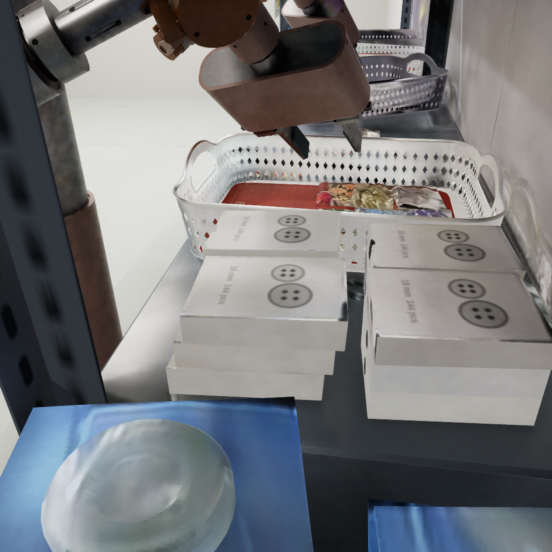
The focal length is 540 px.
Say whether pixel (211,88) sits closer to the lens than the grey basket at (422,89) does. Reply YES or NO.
YES
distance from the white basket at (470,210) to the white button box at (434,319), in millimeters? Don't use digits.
Three hundred forty-nine millimetres
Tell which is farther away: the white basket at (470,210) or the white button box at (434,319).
The white basket
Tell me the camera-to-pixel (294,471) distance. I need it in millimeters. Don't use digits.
Two hundred forty-five millimetres
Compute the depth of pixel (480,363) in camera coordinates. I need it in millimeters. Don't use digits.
Three hundred forty-three millimetres
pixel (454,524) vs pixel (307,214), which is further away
Pixel (307,214)
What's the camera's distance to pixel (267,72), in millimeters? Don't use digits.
Four hundred eighty-one millimetres
